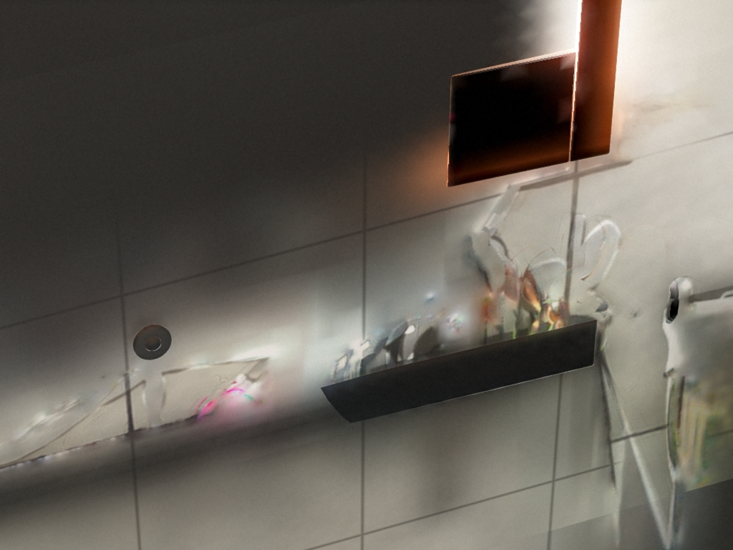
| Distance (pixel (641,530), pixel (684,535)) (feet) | 0.3 |
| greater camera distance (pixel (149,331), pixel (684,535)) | pixel (684,535) |
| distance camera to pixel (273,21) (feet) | 10.5 |
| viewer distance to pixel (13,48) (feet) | 10.1 |
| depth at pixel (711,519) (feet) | 13.2 |
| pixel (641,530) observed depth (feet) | 13.1 |
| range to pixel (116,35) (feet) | 10.3 |
